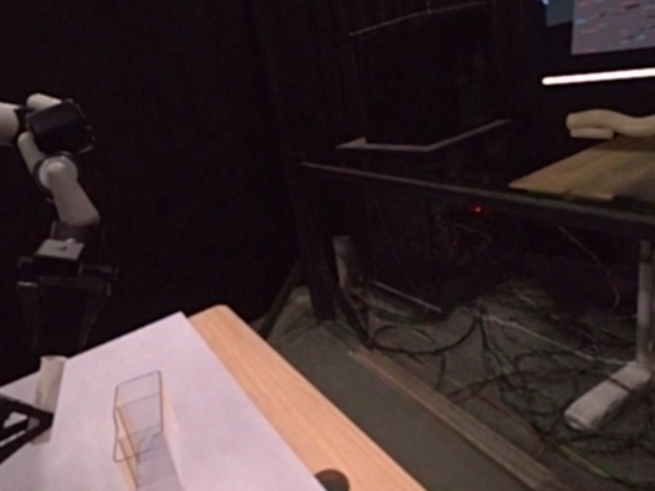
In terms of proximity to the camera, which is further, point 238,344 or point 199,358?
point 238,344

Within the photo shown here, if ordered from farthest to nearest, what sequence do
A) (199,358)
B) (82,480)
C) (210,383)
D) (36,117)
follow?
(199,358) > (210,383) > (82,480) > (36,117)

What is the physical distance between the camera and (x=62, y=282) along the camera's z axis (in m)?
0.455

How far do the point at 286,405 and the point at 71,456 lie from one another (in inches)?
12.59

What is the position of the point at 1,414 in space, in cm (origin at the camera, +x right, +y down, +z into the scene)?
(-31.2, 16.2, 40.0)

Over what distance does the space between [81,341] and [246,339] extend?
424 mm

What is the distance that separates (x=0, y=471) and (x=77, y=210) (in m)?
0.439

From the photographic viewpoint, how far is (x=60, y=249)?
402mm

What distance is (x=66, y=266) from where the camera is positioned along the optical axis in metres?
0.394

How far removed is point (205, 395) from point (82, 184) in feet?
1.298

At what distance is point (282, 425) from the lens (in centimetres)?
66.0

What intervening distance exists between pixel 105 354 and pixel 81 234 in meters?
0.480

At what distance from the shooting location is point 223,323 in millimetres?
947

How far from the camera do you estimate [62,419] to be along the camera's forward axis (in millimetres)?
698

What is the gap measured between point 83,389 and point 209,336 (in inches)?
9.80

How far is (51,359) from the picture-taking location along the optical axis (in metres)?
0.467

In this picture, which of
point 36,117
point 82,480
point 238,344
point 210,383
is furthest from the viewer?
point 238,344

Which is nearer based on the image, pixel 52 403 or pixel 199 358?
pixel 52 403

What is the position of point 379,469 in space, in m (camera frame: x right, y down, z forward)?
(0.058, 0.271, 0.578)

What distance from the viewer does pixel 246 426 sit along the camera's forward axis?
63.6cm

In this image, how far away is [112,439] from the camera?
2.119ft

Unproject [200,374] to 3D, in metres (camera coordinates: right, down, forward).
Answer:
(-0.223, 0.222, 0.759)
